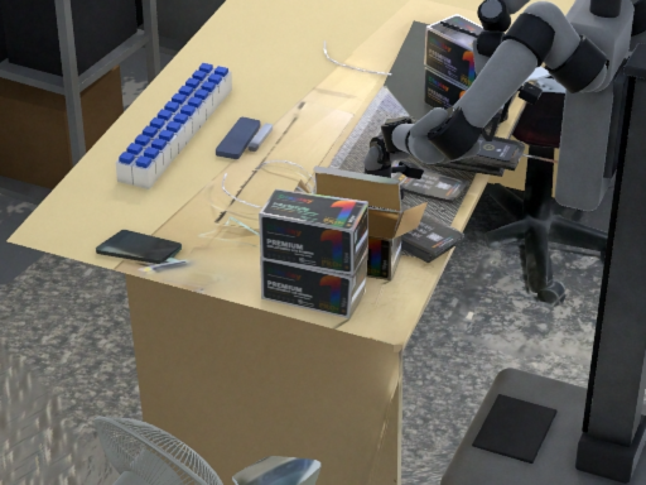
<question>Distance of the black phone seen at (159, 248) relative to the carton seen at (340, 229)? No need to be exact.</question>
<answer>0.5 metres</answer>
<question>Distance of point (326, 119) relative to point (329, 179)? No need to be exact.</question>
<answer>0.5 metres</answer>
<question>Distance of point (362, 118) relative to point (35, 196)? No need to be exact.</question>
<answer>1.4 metres</answer>
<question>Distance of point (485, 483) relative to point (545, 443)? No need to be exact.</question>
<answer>0.2 metres</answer>
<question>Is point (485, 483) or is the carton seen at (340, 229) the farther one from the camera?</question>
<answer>point (485, 483)</answer>
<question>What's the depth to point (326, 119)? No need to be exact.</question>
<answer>3.6 metres</answer>
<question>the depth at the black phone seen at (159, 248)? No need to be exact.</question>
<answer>3.1 metres</answer>
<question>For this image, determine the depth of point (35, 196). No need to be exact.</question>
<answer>4.5 metres</answer>
